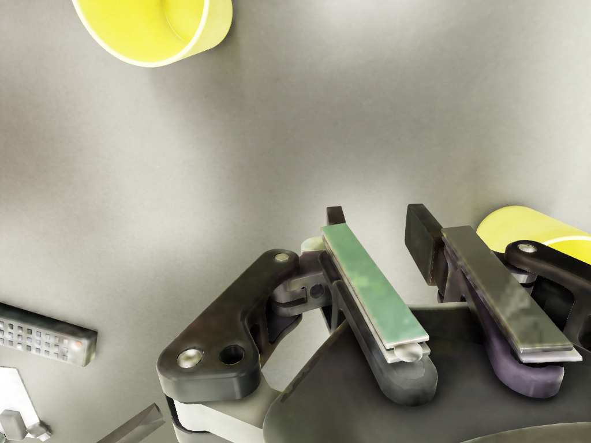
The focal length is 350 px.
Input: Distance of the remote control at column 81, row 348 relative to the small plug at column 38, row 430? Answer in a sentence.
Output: In the real scene, the small plug at column 38, row 430 and the remote control at column 81, row 348 are separated by 8.0 inches, point to point.
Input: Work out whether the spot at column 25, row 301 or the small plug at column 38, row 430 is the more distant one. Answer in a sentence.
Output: Out of the spot at column 25, row 301 and the small plug at column 38, row 430, the one further from the camera is the small plug at column 38, row 430.
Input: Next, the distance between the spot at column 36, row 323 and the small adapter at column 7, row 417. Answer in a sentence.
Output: Going straight from the spot at column 36, row 323 to the small adapter at column 7, row 417 covers 7.5 inches.
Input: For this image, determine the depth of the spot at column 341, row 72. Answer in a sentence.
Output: The spot at column 341, row 72 is at a depth of 10.6 inches.
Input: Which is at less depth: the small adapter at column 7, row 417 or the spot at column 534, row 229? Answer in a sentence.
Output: Of the small adapter at column 7, row 417 and the spot at column 534, row 229, the one in front from the camera's view is the spot at column 534, row 229.
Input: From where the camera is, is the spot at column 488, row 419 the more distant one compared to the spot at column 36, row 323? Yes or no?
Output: No.
